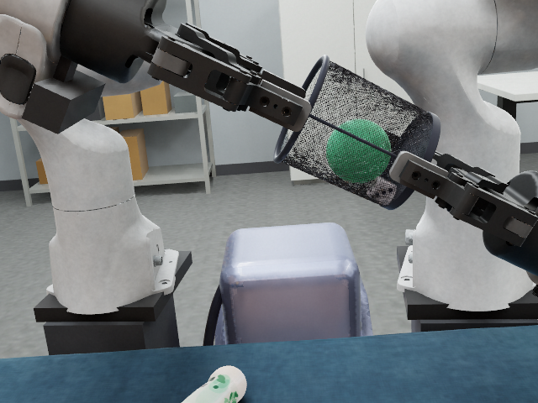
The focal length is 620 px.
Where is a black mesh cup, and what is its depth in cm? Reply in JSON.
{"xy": [429, 140], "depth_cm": 46.9}
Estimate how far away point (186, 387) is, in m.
0.673
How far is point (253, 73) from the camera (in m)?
0.402
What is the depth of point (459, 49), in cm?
68.0
